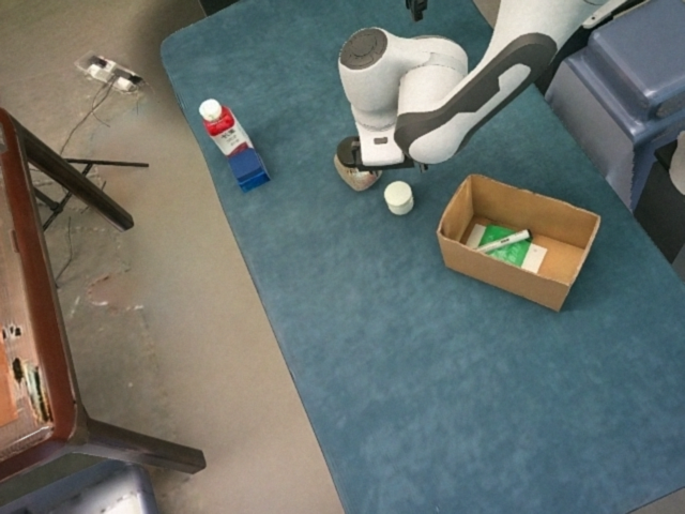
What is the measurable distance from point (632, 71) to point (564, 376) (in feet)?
2.08

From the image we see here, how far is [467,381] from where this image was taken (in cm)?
115.5

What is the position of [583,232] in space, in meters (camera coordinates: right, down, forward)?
(0.424, -0.042, 1.137)

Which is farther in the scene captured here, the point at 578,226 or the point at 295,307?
the point at 295,307

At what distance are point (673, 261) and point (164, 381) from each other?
5.049ft

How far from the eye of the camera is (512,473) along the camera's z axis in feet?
3.54

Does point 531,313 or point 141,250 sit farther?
point 141,250

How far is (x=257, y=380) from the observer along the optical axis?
80.53 inches

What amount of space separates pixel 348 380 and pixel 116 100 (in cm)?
194.6

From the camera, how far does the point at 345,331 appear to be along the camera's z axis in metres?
1.24

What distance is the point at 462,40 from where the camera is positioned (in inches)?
57.17

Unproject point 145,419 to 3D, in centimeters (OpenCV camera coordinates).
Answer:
(-63.5, 52.1, 208.1)

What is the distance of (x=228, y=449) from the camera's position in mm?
1980

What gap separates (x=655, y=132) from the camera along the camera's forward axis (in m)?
1.32

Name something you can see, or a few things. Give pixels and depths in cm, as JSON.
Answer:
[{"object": "white card", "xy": [531, 261], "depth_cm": 120.7}, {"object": "brown cardboard box", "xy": [562, 238], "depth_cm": 119.5}, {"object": "bottle", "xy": [230, 131], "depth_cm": 133.7}, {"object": "blue block", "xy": [257, 174], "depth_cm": 138.6}]

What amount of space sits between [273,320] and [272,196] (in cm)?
28.3

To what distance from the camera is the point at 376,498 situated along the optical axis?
43.80 inches
